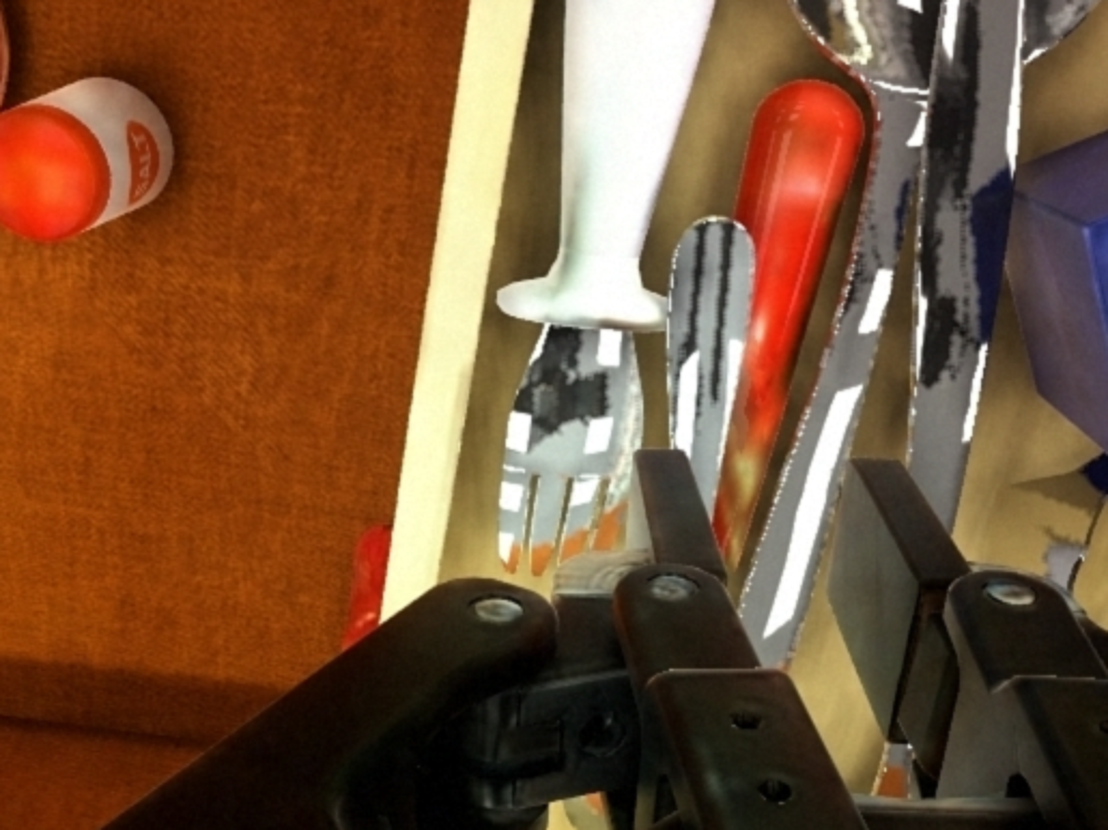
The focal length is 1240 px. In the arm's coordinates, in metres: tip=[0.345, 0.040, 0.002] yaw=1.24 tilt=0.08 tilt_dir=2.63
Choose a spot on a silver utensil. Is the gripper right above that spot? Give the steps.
Silver utensil: at (962, 327)
Going straight down, the gripper lands at: (702, 425)
Error right in the picture ~ 0.040 m
Error up in the picture ~ 0.020 m
Picture right, in the arm's axes = (cos(yaw), sin(yaw)) = (cos(1.24), sin(1.24)) = (0.325, 0.946)
Picture up, in the arm's axes = (-sin(yaw), cos(yaw)) = (-0.946, 0.325)
Move = error right * picture right + error up * picture up = 0.040 * (0.325, 0.946) + 0.020 * (-0.946, 0.325) = (-0.006, 0.044) m
Goal = tip + move = (0.345, 0.040) + (-0.006, 0.044) = (0.339, 0.084) m
Distance to move = sqrt((-0.006)**2 + 0.044**2) = 0.044 m
Lined up (within 0.02 m)? 0.044 >= 0.02, so no
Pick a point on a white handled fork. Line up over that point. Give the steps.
White handled fork: at (650, 46)
Going straight down, the gripper lands at: (702, 425)
Error right in the picture ~ -0.014 m
Error up in the picture ~ 0.061 m
Picture right, in the arm's axes = (cos(yaw), sin(yaw)) = (cos(1.24), sin(1.24)) = (0.325, 0.946)
Picture up, in the arm's axes = (-sin(yaw), cos(yaw)) = (-0.946, 0.325)
Move = error right * picture right + error up * picture up = -0.014 * (0.325, 0.946) + 0.061 * (-0.946, 0.325) = (-0.062, 0.007) m
Goal = tip + move = (0.345, 0.040) + (-0.062, 0.007) = (0.283, 0.047) m
Distance to move = sqrt((-0.062)**2 + 0.007**2) = 0.062 m
Lined up to begin with (within 0.02 m)? 0.062 >= 0.02, so no
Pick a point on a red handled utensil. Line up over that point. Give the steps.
Red handled utensil: at (797, 119)
Going straight down, the gripper lands at: (702, 425)
Error right in the picture ~ 0.010 m
Error up in the picture ~ 0.051 m
Picture right, in the arm's axes = (cos(yaw), sin(yaw)) = (cos(1.24), sin(1.24)) = (0.325, 0.946)
Picture up, in the arm's axes = (-sin(yaw), cos(yaw)) = (-0.946, 0.325)
Move = error right * picture right + error up * picture up = 0.010 * (0.325, 0.946) + 0.051 * (-0.946, 0.325) = (-0.045, 0.026) m
Goal = tip + move = (0.345, 0.040) + (-0.045, 0.026) = (0.300, 0.066) m
Distance to move = sqrt((-0.045)**2 + 0.026**2) = 0.052 m
Lined up to begin with (within 0.02 m)? 0.052 >= 0.02, so no
